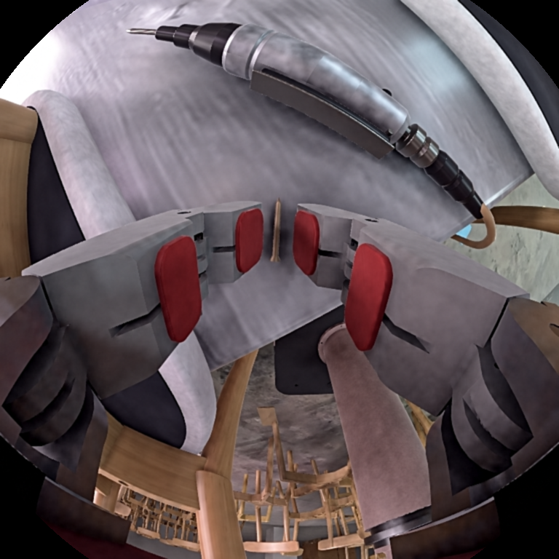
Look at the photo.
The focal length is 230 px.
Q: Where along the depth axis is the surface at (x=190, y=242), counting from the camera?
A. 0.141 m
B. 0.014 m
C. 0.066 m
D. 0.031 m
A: C.
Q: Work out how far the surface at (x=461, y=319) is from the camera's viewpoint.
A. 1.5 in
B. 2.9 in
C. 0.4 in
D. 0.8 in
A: A.
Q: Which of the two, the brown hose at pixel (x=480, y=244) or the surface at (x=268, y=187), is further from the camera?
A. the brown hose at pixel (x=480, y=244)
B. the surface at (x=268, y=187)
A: A.
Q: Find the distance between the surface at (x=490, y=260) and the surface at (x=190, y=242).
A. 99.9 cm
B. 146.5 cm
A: B.
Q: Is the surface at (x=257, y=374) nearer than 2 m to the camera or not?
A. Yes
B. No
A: A.
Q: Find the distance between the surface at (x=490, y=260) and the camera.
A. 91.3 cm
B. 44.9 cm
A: A.
